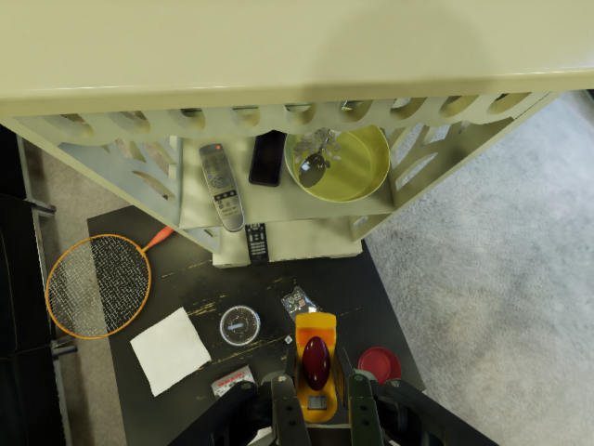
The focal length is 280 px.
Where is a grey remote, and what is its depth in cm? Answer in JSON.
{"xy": [229, 193], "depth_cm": 45.6}
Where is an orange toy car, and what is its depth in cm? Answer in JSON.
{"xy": [314, 407], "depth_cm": 18.2}
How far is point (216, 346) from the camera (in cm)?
78.6
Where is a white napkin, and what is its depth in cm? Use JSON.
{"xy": [168, 339], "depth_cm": 78.3}
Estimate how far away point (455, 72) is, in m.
0.145
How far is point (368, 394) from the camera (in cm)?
13.9
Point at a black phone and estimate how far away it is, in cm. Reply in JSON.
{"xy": [264, 159], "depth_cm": 47.9}
